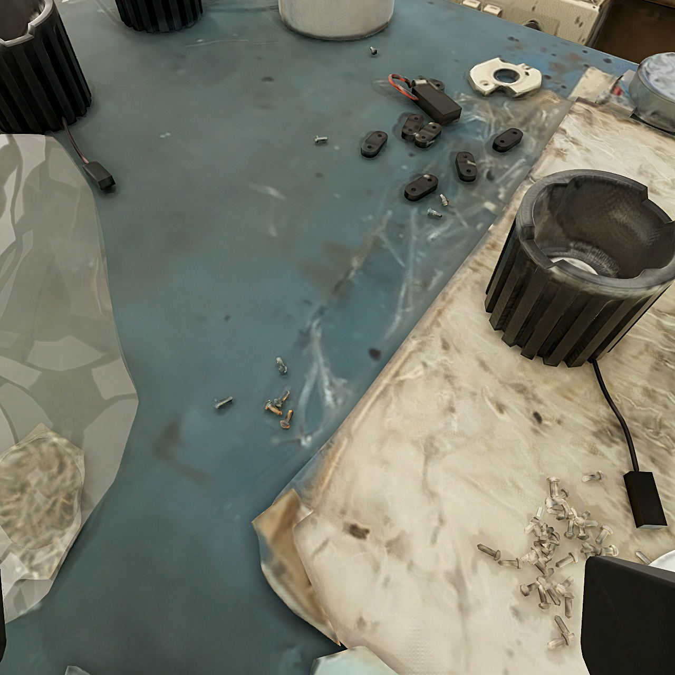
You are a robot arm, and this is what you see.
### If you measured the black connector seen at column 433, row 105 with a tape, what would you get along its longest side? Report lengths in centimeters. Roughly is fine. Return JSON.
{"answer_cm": 5}

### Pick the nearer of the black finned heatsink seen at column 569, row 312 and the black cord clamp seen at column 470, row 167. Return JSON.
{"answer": "black finned heatsink"}

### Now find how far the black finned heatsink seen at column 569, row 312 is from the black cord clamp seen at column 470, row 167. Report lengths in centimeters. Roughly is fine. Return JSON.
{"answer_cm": 13}

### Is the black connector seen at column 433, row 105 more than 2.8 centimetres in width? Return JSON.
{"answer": false}

